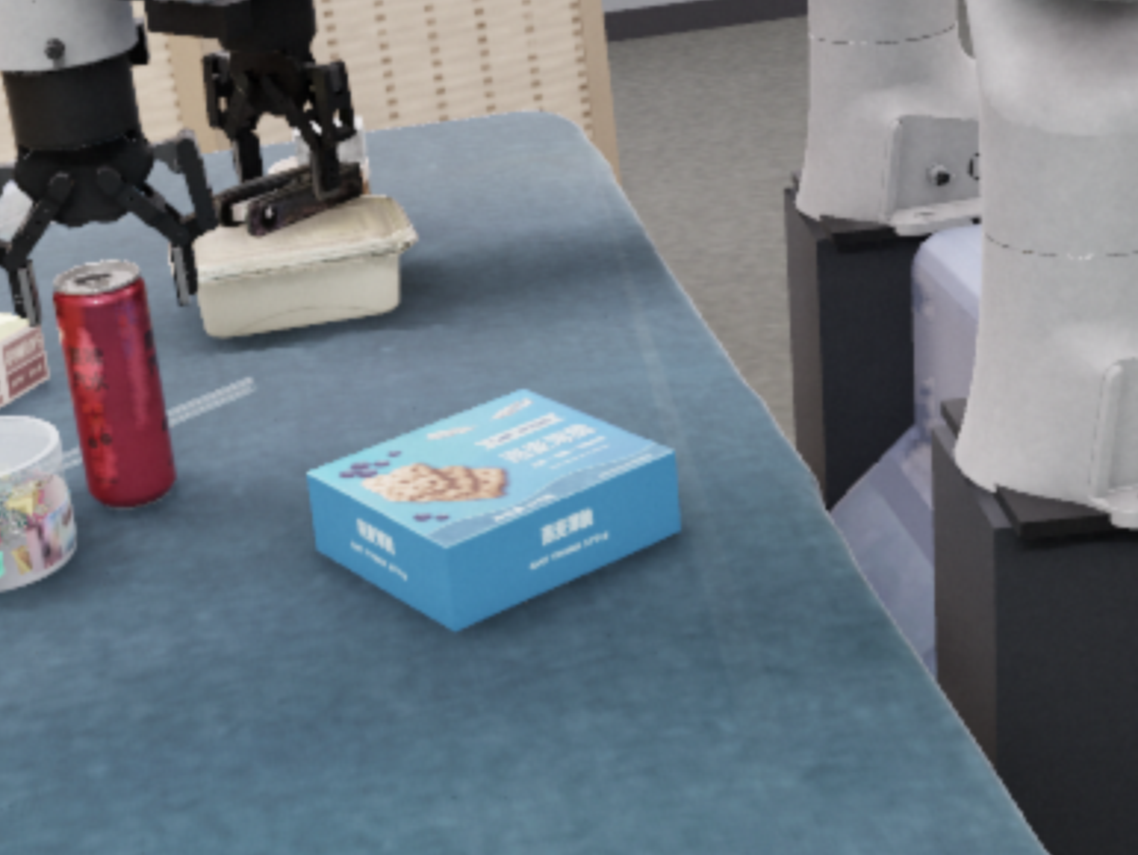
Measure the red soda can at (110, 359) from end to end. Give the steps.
Actual span ≈ 15.3 cm
Endpoints: (94, 263), (135, 506)
Span in the image = √((135 - 94)² + (506 - 263)²) = 246 px
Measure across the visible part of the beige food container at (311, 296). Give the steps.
Actual span ≈ 14.9 cm
Endpoints: (201, 314), (397, 280)
Span in the image = √((397 - 201)² + (314 - 280)²) = 199 px
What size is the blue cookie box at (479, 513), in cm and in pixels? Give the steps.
Actual span ≈ 18.8 cm
Endpoints: (344, 565), (657, 445)
Span in the image = √((657 - 344)² + (565 - 445)²) = 335 px
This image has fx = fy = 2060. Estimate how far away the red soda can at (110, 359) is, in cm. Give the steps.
Distance from the camera = focal length × actual span / span in the image = 2060 × 15.3 / 246 = 128.1 cm
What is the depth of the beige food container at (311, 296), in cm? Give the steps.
Distance from the camera = focal length × actual span / span in the image = 2060 × 14.9 / 199 = 154.2 cm
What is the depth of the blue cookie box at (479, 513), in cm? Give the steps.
Distance from the camera = focal length × actual span / span in the image = 2060 × 18.8 / 335 = 115.6 cm
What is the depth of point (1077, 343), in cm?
109.6
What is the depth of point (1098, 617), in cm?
113.7
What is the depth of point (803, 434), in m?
1.75
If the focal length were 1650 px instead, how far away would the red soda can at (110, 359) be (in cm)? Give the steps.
Distance from the camera = focal length × actual span / span in the image = 1650 × 15.3 / 246 = 102.6 cm
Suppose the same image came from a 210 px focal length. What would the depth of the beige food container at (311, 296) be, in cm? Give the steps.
Distance from the camera = focal length × actual span / span in the image = 210 × 14.9 / 199 = 15.7 cm
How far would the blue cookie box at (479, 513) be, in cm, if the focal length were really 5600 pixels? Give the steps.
Distance from the camera = focal length × actual span / span in the image = 5600 × 18.8 / 335 = 314.3 cm
